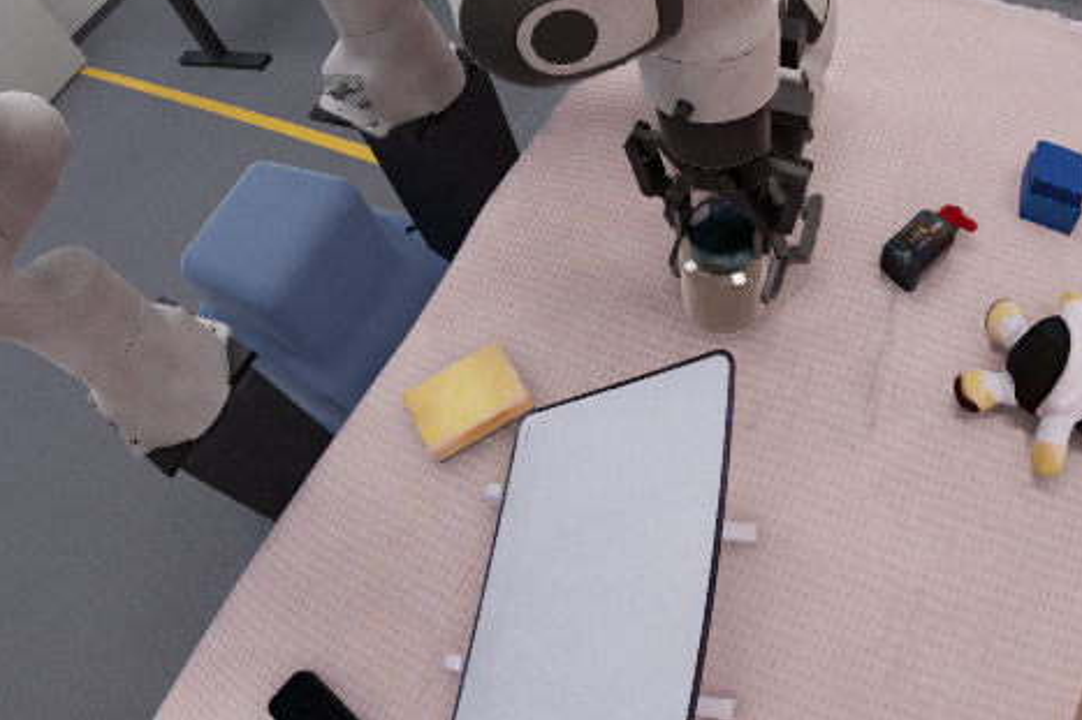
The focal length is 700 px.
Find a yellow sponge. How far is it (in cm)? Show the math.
Pixel: (469, 420)
Edges: (419, 430), (516, 373)
Size in the image = √((516 - 419)² + (430 - 373)²) = 113 px
Real size ≈ 9.9 cm
Distance from the camera = focal length · real size / size in the image = 700 · 9.9 / 113 = 61.3 cm
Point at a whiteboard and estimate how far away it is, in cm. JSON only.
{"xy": [587, 626], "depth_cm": 40.1}
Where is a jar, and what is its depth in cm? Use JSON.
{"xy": [742, 292], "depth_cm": 53.7}
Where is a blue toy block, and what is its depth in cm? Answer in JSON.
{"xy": [1055, 190], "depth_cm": 49.0}
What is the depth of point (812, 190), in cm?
64.3
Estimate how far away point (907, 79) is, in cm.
67.4
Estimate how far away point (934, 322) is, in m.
0.530
